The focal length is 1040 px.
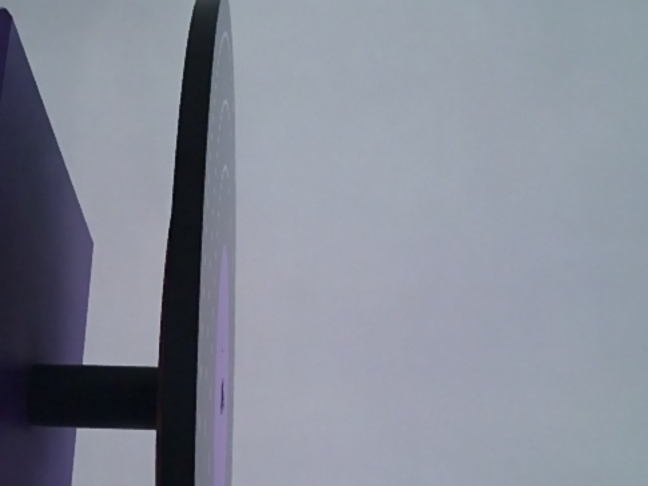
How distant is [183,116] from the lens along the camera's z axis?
0.445 ft

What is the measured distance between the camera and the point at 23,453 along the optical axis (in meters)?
0.186

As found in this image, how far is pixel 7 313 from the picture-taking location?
0.563 feet

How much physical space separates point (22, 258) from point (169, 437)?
0.074 m

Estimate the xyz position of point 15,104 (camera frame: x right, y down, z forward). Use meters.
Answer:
(-0.053, -0.024, 0.175)

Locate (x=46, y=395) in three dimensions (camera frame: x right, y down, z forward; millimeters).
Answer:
(-52, 28, 188)

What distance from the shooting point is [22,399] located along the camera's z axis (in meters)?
0.184

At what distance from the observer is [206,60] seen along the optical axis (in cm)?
14.4

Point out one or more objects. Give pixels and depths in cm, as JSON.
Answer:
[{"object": "record", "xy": [206, 152], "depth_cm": 13.2}]

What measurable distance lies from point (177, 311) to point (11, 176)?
0.212 ft

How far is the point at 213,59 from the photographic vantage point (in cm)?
14.4

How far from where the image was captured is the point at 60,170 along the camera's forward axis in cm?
21.5

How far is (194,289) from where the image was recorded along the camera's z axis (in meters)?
0.124
